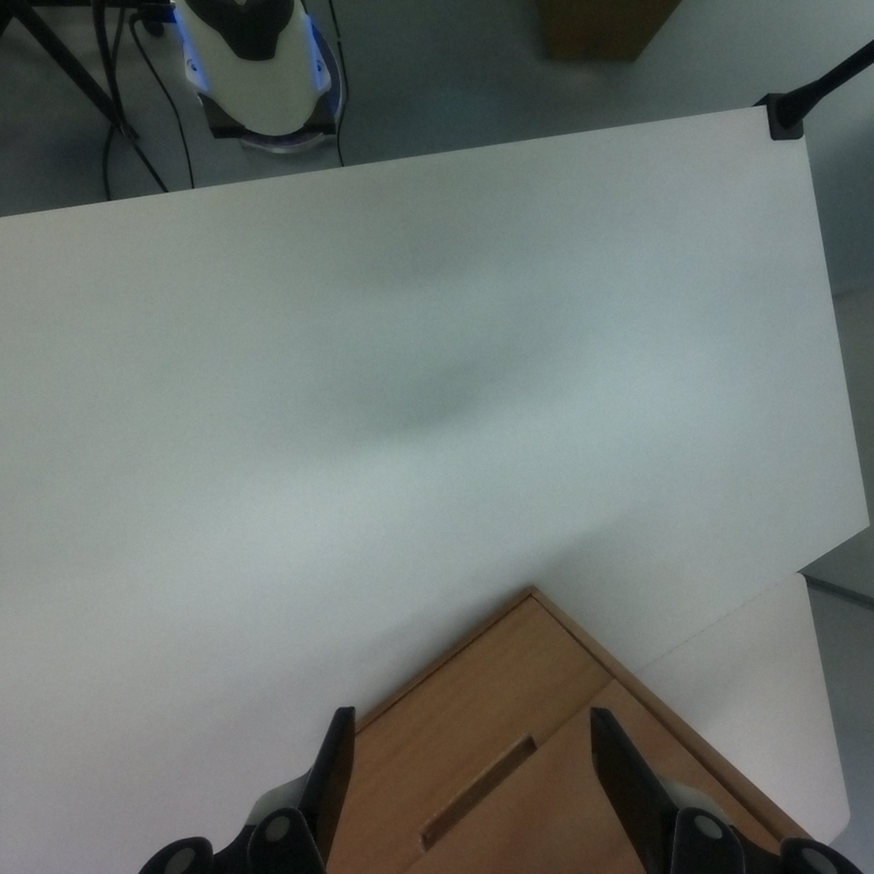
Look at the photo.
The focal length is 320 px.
### From the wrist camera, does the spot at (231, 439) show up left or right of the gripper?
left

### From the wrist camera, does the spot at (46, 591) show up left or right of the gripper?
left

### From the wrist camera, does the spot at (291, 419) show up left or right of the gripper?
left

### How far should the end effector advance along its axis to be level with the spot at (231, 439)?
~213 millimetres

